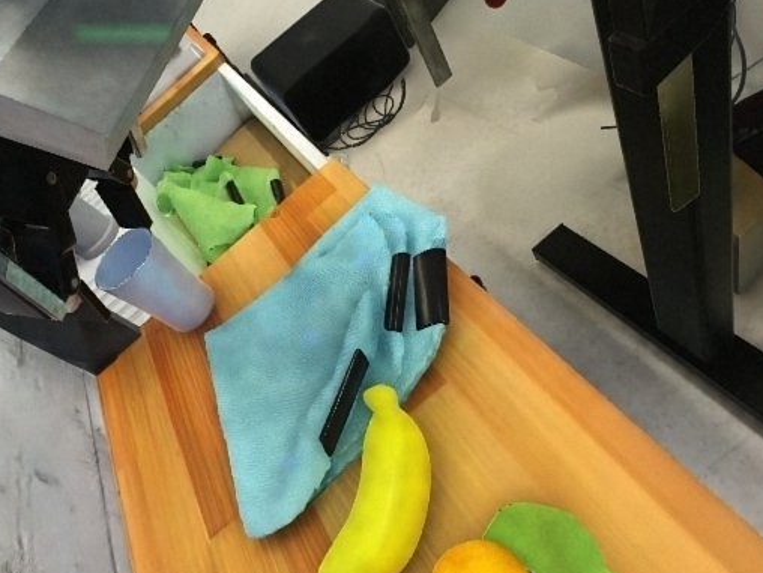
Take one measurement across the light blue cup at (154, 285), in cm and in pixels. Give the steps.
Actual size ≈ 4.2 cm
Endpoints: (142, 309), (172, 253)
Size in the image = √((172 − 142)² + (309 − 253)²) = 64 px
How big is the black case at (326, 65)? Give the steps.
Actual size ≈ 37.2 cm
Endpoints: (278, 106), (390, 14)
Size in the image = √((390 − 278)² + (106 − 14)²) = 145 px
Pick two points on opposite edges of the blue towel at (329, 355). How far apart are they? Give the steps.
Actual size ≈ 15.7 cm
Endpoints: (227, 446), (445, 254)
Size in the image = √((445 − 227)² + (446 − 254)²) = 290 px
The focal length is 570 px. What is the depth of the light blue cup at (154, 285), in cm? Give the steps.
Depth = focal length × actual size ÷ size in the image = 570 × 4.2 ÷ 64 = 37.4 cm
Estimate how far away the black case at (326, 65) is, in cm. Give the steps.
Depth = focal length × actual size ÷ size in the image = 570 × 37.2 ÷ 145 = 146.2 cm
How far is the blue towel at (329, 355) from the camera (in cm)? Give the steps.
Depth = focal length × actual size ÷ size in the image = 570 × 15.7 ÷ 290 = 30.9 cm
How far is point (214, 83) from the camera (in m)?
0.665
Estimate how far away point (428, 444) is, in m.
0.267
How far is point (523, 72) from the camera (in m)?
1.276
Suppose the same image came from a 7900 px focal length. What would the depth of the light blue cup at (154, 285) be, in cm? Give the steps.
Depth = focal length × actual size ÷ size in the image = 7900 × 4.2 ÷ 64 = 518.4 cm
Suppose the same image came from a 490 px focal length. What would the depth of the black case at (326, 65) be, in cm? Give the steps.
Depth = focal length × actual size ÷ size in the image = 490 × 37.2 ÷ 145 = 125.7 cm
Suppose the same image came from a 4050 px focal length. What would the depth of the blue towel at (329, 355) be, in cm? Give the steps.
Depth = focal length × actual size ÷ size in the image = 4050 × 15.7 ÷ 290 = 219.3 cm
